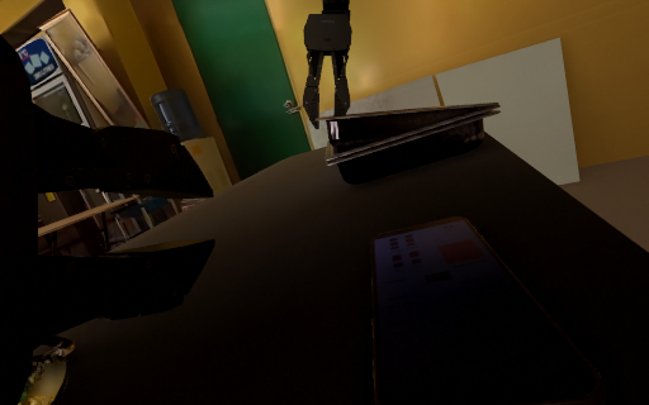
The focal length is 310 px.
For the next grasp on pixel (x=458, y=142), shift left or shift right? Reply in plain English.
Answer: Right for pixel (x=458, y=142).
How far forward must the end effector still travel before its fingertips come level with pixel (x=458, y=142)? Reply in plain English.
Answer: Approx. 0.261 metres.
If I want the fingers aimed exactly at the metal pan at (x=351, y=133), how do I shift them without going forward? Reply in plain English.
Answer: Go 0.116 metres to the right and 0.122 metres up.
